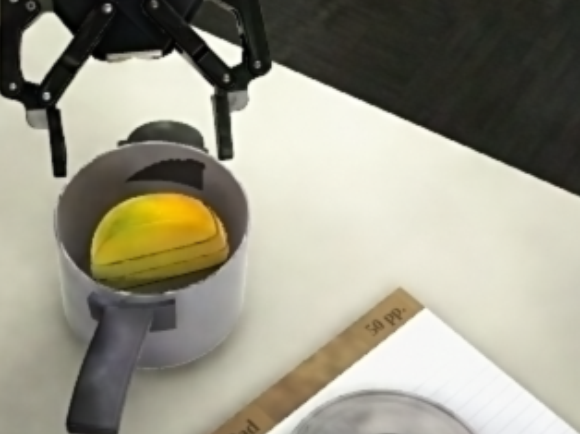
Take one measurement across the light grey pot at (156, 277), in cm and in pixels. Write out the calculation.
Physical size ~ 11.0 cm
Edge pixels: (61, 283), (245, 272)
Size in pixels = sqrt((245 - 61)**2 + (283 - 272)**2) = 184 px
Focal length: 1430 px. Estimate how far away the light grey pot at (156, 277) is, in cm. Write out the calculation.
Distance = focal length * physical size / size in pixels = 1430 * 11.0 / 184 = 85.5 cm
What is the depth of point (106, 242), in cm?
77.9
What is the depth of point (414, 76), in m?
2.549
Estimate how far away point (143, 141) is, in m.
0.897
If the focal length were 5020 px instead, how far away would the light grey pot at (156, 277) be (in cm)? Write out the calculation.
Distance = focal length * physical size / size in pixels = 5020 * 11.0 / 184 = 300.1 cm
